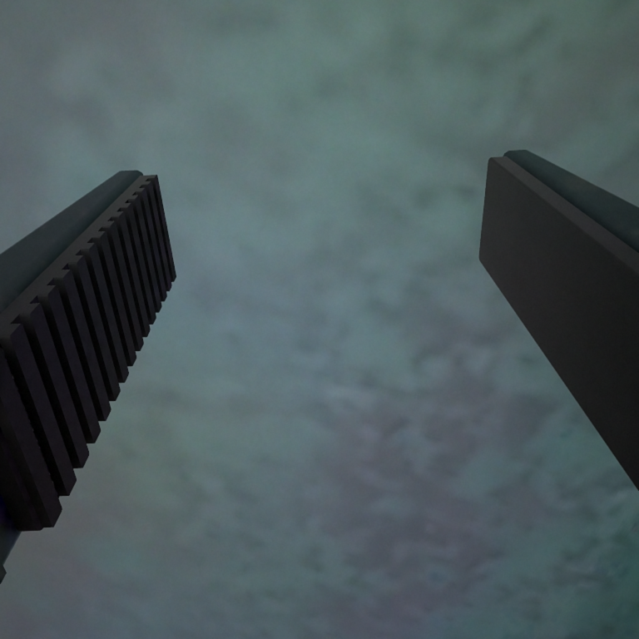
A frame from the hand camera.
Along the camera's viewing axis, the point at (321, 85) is 164 mm out.
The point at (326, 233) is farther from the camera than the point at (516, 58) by 32 mm.
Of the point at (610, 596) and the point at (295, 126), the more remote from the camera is the point at (610, 596).
